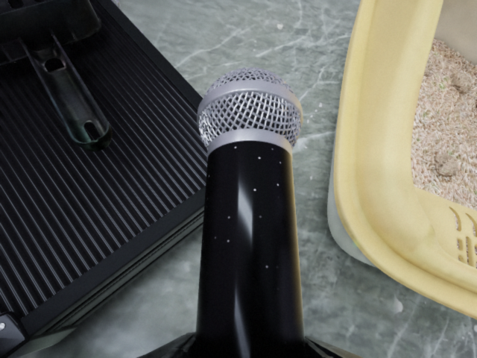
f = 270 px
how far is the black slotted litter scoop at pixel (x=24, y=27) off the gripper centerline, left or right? Left: 15.9cm
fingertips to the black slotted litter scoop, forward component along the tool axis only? 14.5cm
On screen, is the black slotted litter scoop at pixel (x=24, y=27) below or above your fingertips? Above
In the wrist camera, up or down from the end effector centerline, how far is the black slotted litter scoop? Up: 12.5cm
